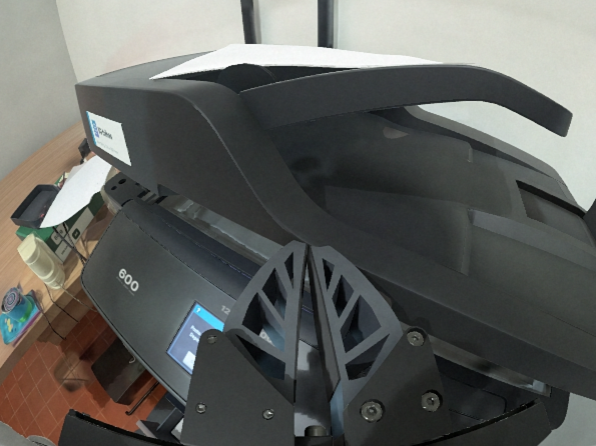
camera range to the flat turquoise rectangular slab at (14,327): 0.43 m
the point at (329,101) vs the white paper sheet at (74,201) nearer: The point at (329,101)
viewer distance to the dark grey pole at (326,10): 0.38 m
camera range to the point at (378,97): 0.08 m
depth to the point at (398,270): 0.10 m
camera range to the point at (179,394): 0.15 m
direct distance the point at (329,101)–the white paper sheet at (74,201): 0.74 m
